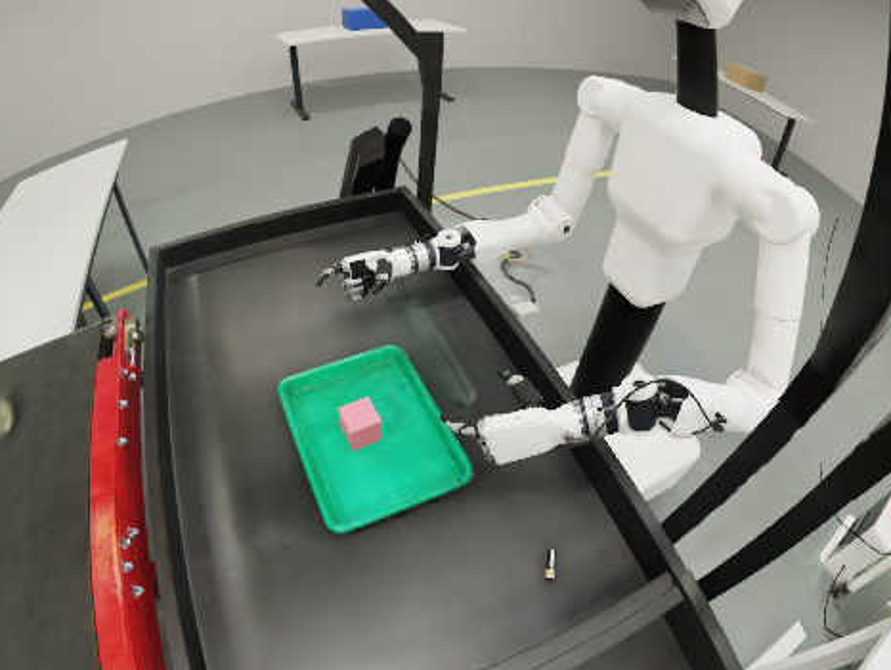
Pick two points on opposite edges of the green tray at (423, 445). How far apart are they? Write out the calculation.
Physical span: about 26.3 cm
Edge pixels: (302, 460), (439, 407)
Apparent span = sqrt((439 - 302)^2 + (460 - 407)^2) = 147 px
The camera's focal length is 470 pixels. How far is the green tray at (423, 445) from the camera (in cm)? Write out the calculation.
Distance = focal length * physical span / apparent span = 470 * 26.3 / 147 = 84.1 cm
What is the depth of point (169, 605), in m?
0.589
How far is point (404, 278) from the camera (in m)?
1.134
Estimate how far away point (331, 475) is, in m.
0.807
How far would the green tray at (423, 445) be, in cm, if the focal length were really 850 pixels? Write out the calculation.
Distance = focal length * physical span / apparent span = 850 * 26.3 / 147 = 152.1 cm
